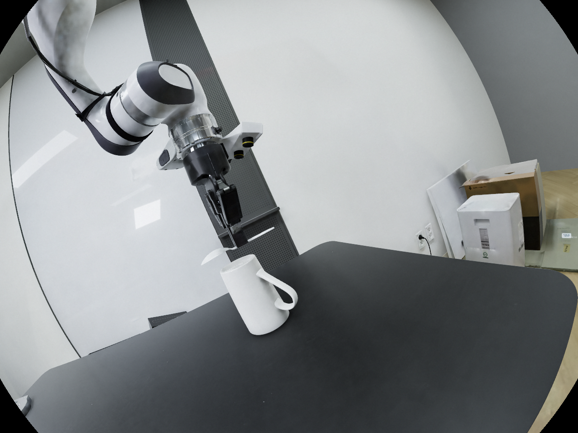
By my estimate, pixel 286,22 is 1.12 metres from the camera.
Of the white mug located at 258,288 and pixel 216,243, the camera is closer to the white mug located at 258,288.
Seen from the camera, of pixel 161,358 and pixel 224,94 the further one is pixel 224,94.
By my estimate, pixel 250,66 is 1.06 metres from the camera.
